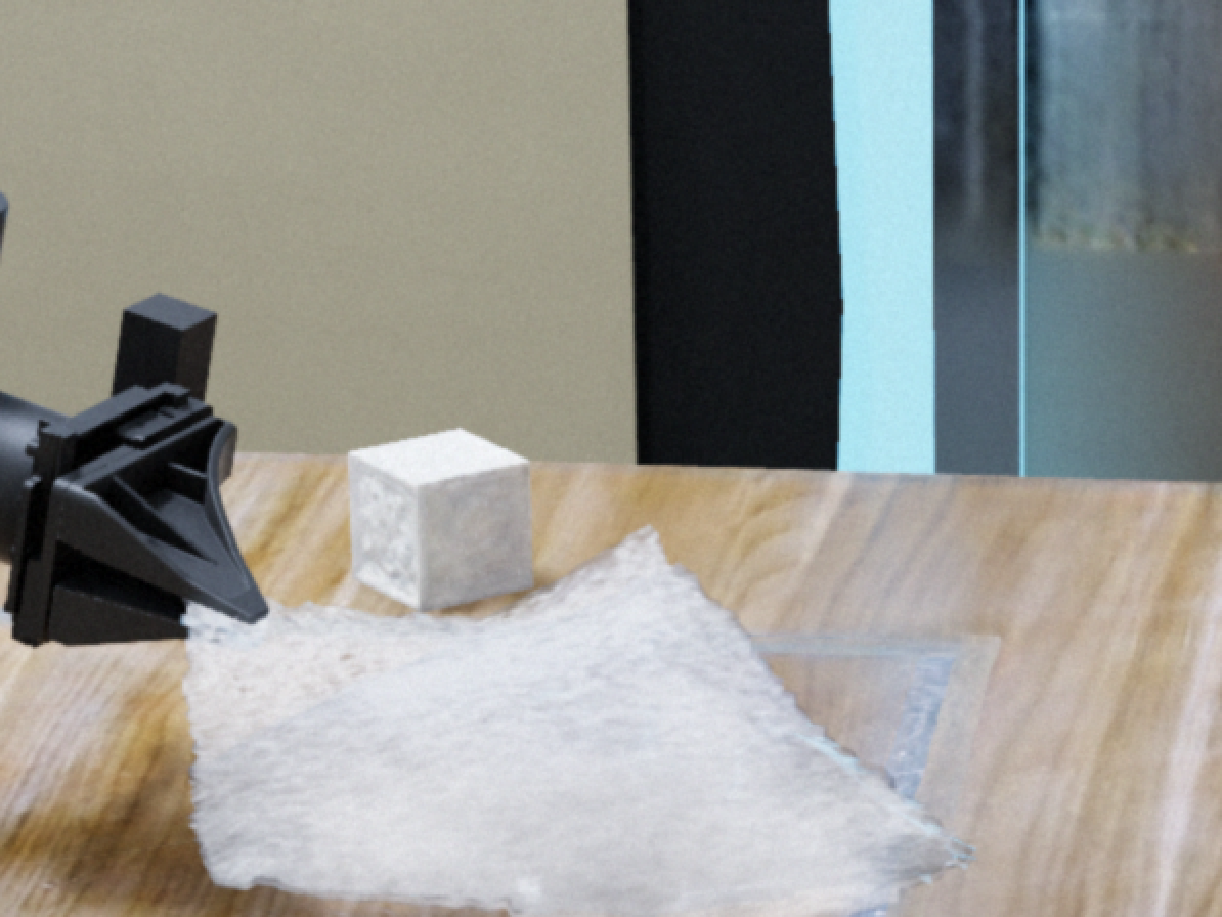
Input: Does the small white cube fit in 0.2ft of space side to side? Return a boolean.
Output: false
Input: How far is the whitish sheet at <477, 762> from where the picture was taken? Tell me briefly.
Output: 7.5ft.
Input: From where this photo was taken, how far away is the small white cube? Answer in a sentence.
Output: It's 9.0ft away.
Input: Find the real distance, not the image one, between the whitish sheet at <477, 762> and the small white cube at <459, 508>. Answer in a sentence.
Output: I get 1.6ft.
